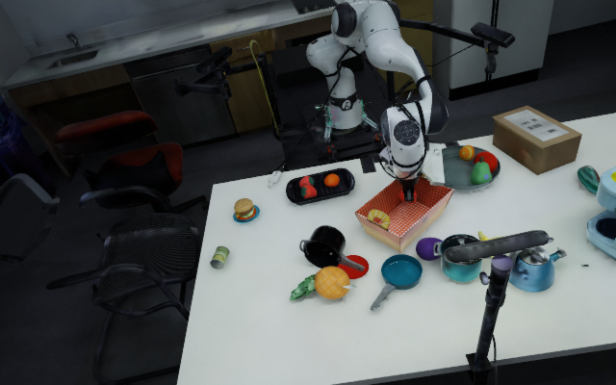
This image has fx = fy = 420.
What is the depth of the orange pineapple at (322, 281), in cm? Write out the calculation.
True span ~ 7.7 cm
Edge pixels: (322, 268), (323, 297)
Span in the image = sqrt((323 - 322)**2 + (297 - 268)**2) = 29 px
Depth = focal length * true span / span in the image = 420 * 7.7 / 29 = 111.5 cm
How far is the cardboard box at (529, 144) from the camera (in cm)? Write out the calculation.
True span ~ 19.9 cm
Edge pixels: (520, 163), (545, 115)
Span in the image = sqrt((545 - 520)**2 + (163 - 115)**2) = 54 px
Depth = focal length * true span / span in the image = 420 * 19.9 / 54 = 154.8 cm
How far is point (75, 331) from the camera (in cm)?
225.6
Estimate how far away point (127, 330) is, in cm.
220.1
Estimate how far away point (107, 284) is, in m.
1.86
